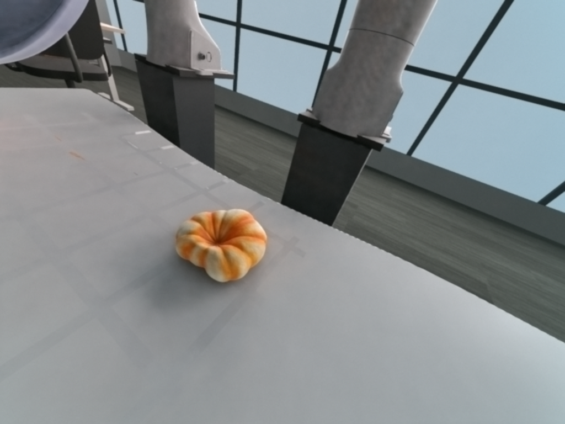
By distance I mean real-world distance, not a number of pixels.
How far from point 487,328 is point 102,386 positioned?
0.405 meters

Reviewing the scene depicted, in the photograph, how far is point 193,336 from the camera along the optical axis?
17.4 cm

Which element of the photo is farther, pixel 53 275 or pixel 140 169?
pixel 140 169

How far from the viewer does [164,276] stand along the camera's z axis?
0.209 metres

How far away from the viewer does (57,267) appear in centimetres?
19.3

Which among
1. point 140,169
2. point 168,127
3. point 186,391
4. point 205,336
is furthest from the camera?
point 168,127

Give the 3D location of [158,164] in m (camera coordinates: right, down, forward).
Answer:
(-0.235, -0.089, 0.367)

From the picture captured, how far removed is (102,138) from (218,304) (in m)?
0.434

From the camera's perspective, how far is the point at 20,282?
17.7cm

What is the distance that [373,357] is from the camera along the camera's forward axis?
0.192 metres

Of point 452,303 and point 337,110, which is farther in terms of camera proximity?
point 337,110

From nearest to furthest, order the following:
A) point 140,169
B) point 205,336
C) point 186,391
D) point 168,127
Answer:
1. point 186,391
2. point 205,336
3. point 140,169
4. point 168,127

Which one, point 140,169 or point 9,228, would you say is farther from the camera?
point 140,169

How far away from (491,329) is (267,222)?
1.065ft

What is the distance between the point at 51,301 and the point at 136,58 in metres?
0.630

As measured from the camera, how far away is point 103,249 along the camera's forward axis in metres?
0.217

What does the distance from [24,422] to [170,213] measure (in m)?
0.205

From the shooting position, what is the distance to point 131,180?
0.317 meters

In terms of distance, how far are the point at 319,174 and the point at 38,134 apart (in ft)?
1.754

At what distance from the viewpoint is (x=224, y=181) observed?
373 millimetres

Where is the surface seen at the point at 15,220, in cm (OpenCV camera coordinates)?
(-30.3, 1.0, 22.1)

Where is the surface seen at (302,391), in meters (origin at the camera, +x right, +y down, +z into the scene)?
(0.017, 0.149, 0.161)

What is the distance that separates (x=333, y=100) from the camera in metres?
0.348
